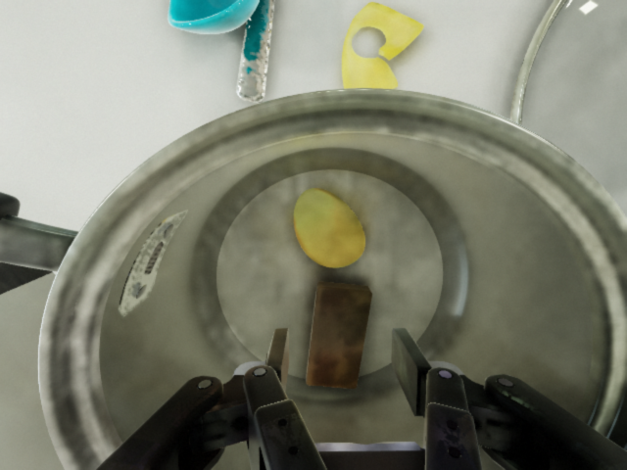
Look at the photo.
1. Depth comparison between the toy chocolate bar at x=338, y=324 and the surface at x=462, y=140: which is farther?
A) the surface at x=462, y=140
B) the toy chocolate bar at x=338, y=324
B
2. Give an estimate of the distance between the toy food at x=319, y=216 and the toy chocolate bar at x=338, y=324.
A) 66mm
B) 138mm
A
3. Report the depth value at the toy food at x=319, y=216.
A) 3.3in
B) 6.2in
B
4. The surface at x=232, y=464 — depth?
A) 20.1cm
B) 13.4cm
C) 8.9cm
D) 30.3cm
B
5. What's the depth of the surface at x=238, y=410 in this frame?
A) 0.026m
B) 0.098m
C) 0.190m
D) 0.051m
B
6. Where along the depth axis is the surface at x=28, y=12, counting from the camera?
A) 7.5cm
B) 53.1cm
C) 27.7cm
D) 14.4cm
D
